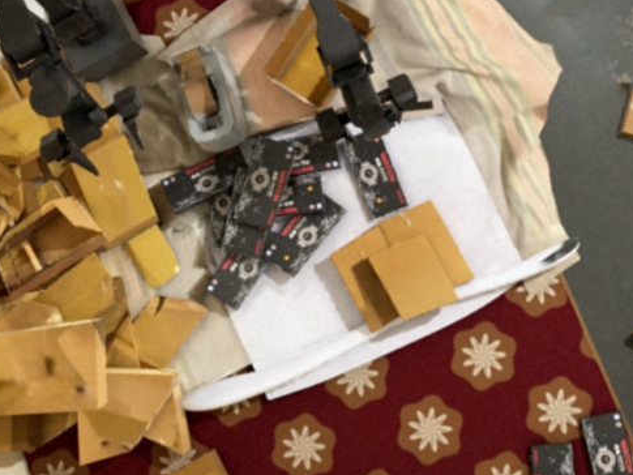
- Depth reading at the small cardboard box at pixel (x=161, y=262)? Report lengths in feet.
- 6.1 ft
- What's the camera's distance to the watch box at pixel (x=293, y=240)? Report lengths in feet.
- 5.9 ft
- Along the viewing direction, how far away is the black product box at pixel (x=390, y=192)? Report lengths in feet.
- 5.9 ft
